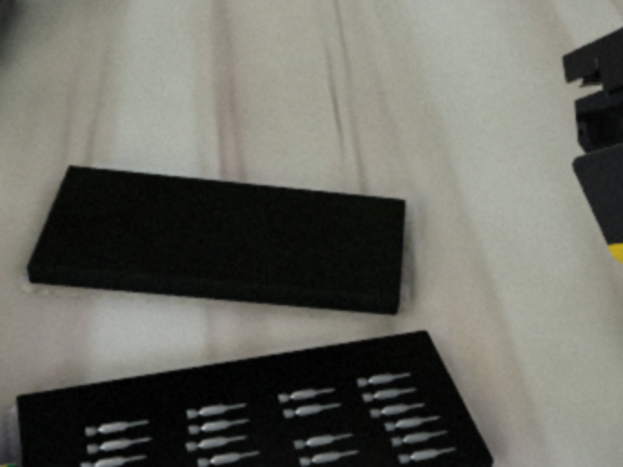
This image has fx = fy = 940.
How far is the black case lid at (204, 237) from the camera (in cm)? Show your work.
Real size: about 14.3 cm
Opposite edges: (43, 223), (403, 256)
Apparent size = sqrt((403 - 43)^2 + (256 - 223)^2) = 362 px
Distance = focal length * real size / apparent size = 940 * 14.3 / 362 = 37.1 cm
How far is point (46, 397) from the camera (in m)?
0.310
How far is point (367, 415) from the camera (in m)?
0.321
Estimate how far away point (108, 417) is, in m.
0.307
